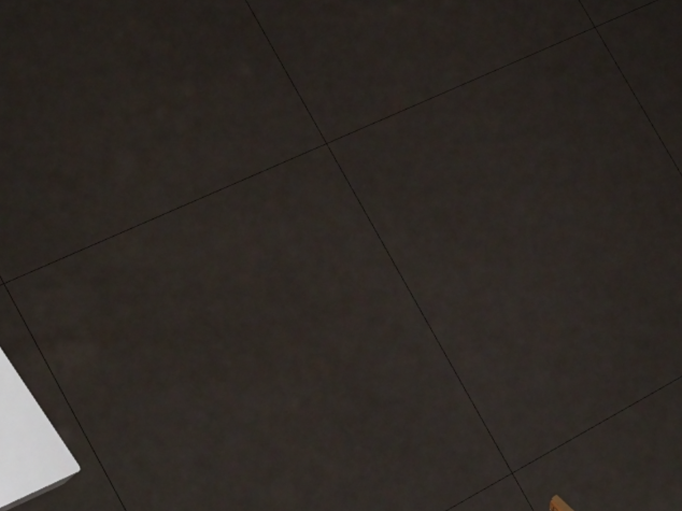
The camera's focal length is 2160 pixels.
How far away from the viewer does the spot at 627,389 sit, in m?
Answer: 2.5 metres
Find the distance between the spot at 370,213 and the camera. I need it in m.
Answer: 2.5 metres
Estimate the camera's range to the spot at 434,351. I need it in m.
Answer: 2.4 metres
From the camera, how far is the spot at 47,64, in m?
Answer: 2.4 metres
Could you check if the spot at 501,0 is closer to the camera than 1.2 metres?
Answer: No
depth of the spot at 543,442
I need it in m.
Answer: 2.4 metres
